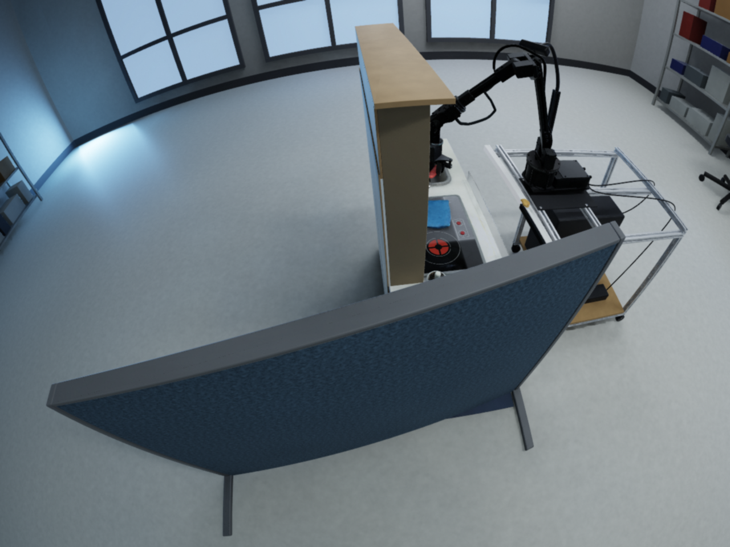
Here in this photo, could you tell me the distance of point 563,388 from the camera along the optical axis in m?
1.050

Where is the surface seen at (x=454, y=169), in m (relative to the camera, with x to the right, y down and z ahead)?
(0.283, -0.328, 1.019)

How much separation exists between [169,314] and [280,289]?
1.888 feet

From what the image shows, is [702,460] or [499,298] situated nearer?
[499,298]

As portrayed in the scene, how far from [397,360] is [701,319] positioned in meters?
1.686

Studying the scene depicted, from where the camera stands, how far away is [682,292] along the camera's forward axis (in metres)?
1.195

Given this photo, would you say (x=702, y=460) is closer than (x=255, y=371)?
No

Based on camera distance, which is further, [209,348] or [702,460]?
[702,460]

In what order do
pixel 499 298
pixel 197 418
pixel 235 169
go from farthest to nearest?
1. pixel 235 169
2. pixel 197 418
3. pixel 499 298

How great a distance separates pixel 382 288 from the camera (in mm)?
1417

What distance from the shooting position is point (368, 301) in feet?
1.491

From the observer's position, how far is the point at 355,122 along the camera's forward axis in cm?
238.5

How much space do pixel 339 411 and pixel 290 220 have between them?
126.1cm

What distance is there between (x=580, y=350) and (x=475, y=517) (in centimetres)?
73.9

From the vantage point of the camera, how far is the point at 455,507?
0.861 metres

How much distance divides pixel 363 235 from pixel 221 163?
1354mm

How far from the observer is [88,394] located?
0.389 metres

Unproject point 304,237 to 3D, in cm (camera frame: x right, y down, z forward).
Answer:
(-29.8, -17.5, 165.1)

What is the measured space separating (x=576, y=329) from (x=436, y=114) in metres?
1.009

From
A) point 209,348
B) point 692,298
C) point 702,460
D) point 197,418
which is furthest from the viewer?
point 692,298

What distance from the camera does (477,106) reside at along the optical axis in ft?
8.001

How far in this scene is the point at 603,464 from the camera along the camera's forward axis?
0.846 metres

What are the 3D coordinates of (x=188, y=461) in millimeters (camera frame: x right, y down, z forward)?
(-474, 505, 737)
